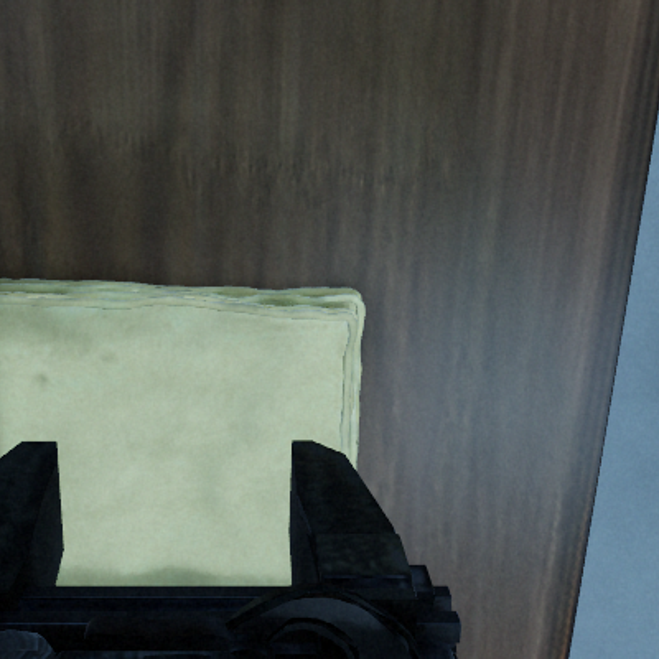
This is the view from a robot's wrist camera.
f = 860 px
Point (598, 448) lies ahead of the gripper tips, along the gripper axis, by 5.6 cm.
Point (392, 15) lies ahead of the gripper tips, along the gripper axis, by 5.9 cm.
Point (206, 18) lies ahead of the gripper tips, along the gripper axis, by 5.9 cm.
In the tool frame, the up-or-down offset from the tool line to point (206, 18) is 9.4 cm up.
Horizontally, point (392, 15) is offset from the gripper to the right.
Relative to the end effector, point (598, 448) falls on the right.
I need to move sideways to line up with point (206, 18), and the move is 0.5 cm right.
